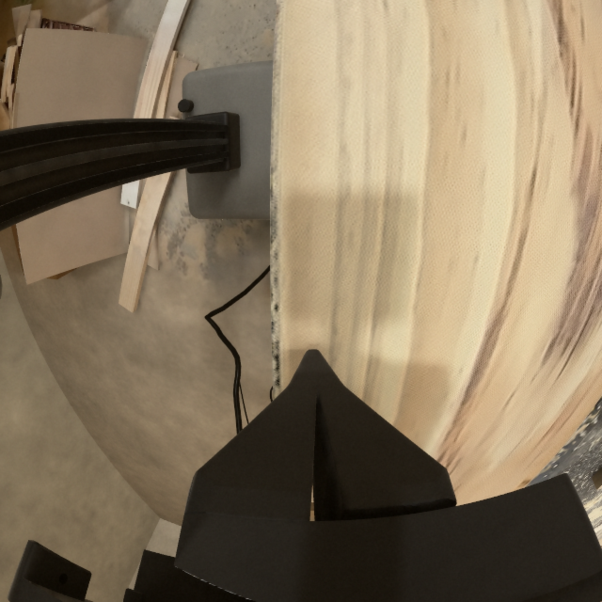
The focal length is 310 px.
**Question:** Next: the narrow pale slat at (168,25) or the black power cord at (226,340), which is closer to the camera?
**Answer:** The black power cord

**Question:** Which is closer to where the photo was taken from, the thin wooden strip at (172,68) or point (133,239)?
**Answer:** The thin wooden strip at (172,68)

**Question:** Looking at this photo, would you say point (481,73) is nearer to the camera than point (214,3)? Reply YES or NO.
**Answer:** YES

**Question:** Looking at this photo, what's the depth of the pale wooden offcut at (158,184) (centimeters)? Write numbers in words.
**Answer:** Ninety-nine centimetres

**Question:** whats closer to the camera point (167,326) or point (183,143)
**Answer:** Point (183,143)

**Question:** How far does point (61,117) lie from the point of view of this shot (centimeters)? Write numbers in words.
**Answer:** Sixty-six centimetres

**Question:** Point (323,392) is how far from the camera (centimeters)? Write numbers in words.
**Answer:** Seven centimetres

